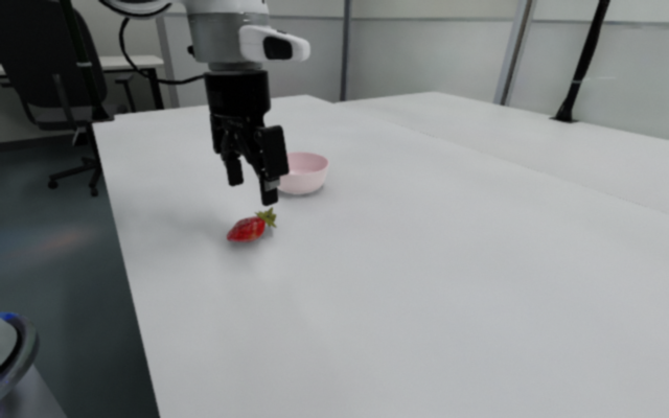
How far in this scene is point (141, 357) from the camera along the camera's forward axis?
1.18 metres

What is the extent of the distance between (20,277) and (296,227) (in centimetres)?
171.9

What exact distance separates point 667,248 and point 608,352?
28.5 cm

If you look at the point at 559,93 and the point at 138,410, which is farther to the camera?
the point at 559,93

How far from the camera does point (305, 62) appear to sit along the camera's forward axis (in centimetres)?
193.8

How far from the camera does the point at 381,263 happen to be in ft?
1.49

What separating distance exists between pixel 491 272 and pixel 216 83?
1.344 feet

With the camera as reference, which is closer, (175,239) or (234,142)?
(234,142)

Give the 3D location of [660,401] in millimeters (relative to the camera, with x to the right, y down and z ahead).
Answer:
(283, 167, 293)

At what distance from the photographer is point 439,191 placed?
25.65 inches

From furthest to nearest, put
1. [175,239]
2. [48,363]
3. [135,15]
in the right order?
[48,363], [175,239], [135,15]

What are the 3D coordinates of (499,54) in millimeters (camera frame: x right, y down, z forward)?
(665, -623, 1365)

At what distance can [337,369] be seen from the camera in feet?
1.03

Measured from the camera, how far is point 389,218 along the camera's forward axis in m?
0.56

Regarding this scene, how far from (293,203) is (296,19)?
5.174 ft

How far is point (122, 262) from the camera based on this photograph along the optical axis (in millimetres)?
1639

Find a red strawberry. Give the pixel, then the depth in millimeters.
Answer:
(252, 229), 479 millimeters

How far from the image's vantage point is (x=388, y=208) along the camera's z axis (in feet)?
1.93
